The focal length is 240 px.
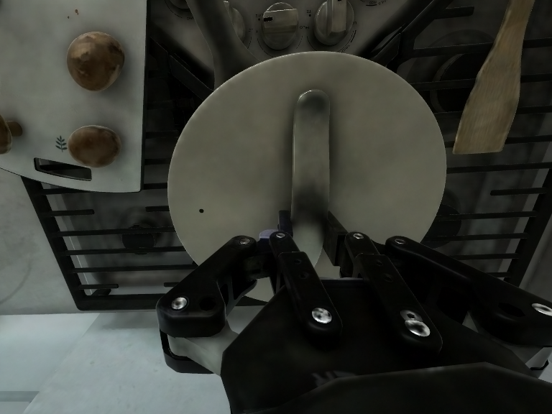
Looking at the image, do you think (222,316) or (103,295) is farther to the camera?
(103,295)

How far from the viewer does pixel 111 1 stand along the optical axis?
0.753 feet

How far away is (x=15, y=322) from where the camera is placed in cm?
41.6

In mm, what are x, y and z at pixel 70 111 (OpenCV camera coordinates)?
(-259, -120, 262)

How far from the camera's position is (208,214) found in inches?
6.93

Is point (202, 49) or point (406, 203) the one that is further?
point (202, 49)

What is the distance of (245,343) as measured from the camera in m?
0.068

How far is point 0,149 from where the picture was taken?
0.236m

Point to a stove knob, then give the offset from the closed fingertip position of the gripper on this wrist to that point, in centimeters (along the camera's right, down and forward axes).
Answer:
(273,31), offset (-2.4, -20.9, 9.4)

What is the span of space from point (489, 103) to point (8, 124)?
0.582 meters

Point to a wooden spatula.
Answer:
[495, 101]

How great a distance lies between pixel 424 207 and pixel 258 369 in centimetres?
17.4

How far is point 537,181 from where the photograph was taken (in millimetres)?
418

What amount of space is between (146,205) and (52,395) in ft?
1.020

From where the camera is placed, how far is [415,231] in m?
0.198

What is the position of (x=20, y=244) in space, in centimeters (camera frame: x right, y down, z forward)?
(-47.8, 6.8, 37.6)

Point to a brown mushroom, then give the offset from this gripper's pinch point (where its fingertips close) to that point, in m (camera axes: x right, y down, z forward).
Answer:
[85, 142], offset (-0.232, -0.083, 0.062)

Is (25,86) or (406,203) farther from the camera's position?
(25,86)

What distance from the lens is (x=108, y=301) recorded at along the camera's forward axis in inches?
15.08

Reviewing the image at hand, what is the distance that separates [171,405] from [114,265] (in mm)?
266
